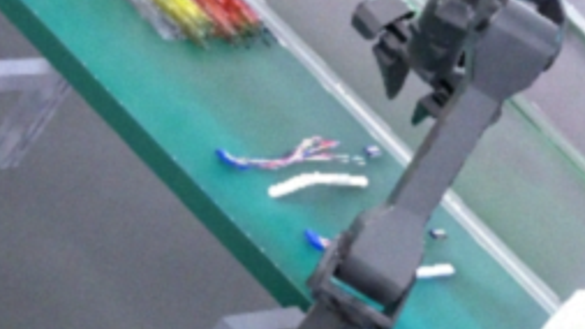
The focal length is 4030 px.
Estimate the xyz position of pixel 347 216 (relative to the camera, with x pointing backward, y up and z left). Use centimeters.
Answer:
(-426.9, -5.5, -5.9)

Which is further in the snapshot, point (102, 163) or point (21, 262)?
point (102, 163)

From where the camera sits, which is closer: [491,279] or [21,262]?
[491,279]

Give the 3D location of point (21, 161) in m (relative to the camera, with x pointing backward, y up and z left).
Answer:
(-5.707, 0.005, 0.383)

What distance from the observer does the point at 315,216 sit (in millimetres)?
4220

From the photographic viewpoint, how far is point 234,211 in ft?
13.490

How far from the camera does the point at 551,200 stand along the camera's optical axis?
467.1 centimetres

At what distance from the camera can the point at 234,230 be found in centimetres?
409.0

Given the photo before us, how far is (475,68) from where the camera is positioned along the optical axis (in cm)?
388.1

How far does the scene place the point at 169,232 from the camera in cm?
580.5

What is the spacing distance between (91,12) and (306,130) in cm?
27.6

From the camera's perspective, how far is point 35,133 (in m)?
5.645

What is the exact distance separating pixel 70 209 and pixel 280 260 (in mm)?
1619

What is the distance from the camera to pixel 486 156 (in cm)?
466.2

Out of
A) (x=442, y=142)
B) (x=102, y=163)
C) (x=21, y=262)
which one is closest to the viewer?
(x=442, y=142)

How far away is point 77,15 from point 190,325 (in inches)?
54.97

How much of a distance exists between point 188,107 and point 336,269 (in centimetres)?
40.7
